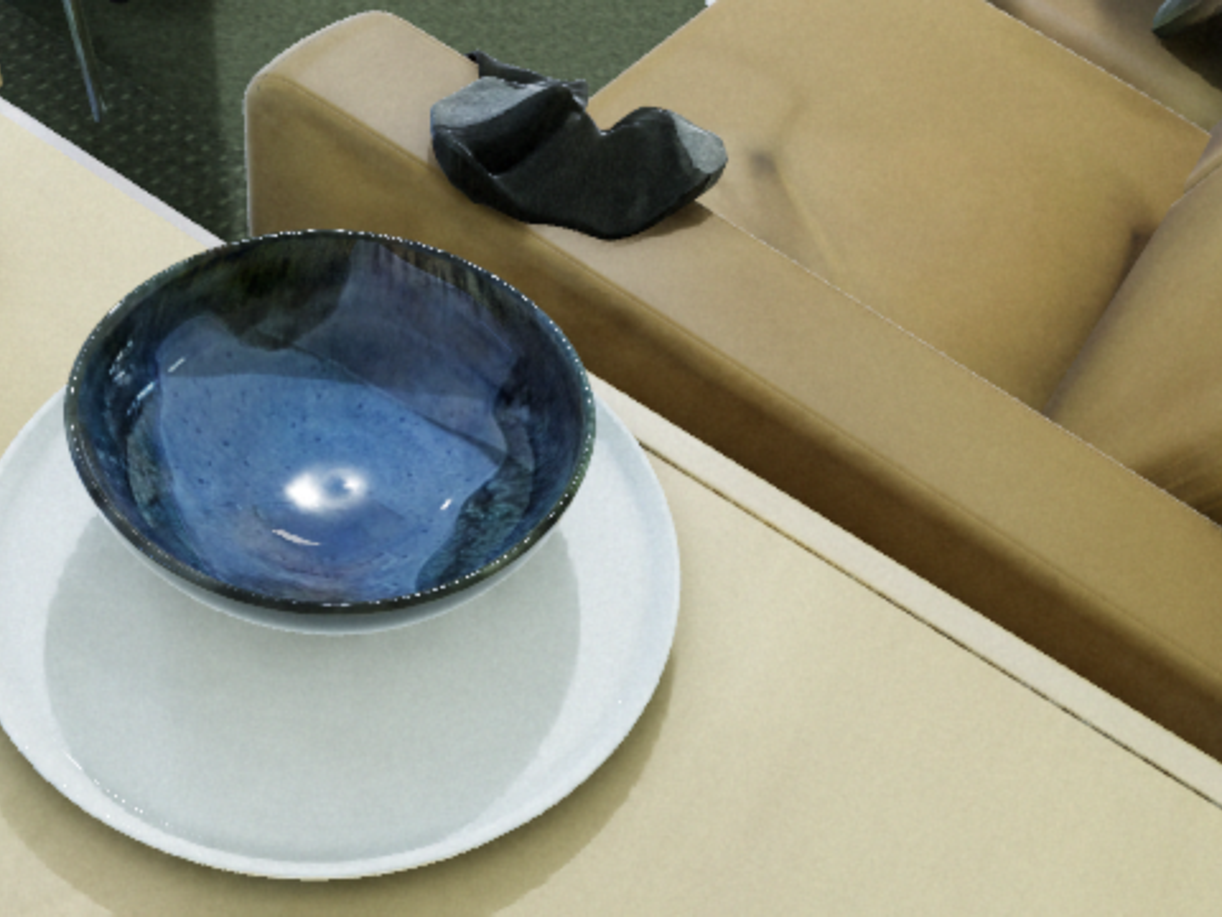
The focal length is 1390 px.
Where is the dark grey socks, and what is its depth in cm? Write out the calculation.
Pixel: (594, 187)
Edge pixels: (430, 109), (694, 199)
Apparent size = √((694 - 430)² + (199 - 109)²) = 279 px
Real size ≈ 14.9 cm
Depth = focal length · real size / apparent size = 1390 · 14.9 / 279 = 74.2 cm
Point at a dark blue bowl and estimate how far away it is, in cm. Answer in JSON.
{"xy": [227, 452], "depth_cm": 54.8}
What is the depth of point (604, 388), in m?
0.64
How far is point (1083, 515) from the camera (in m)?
0.72
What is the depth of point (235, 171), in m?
1.64
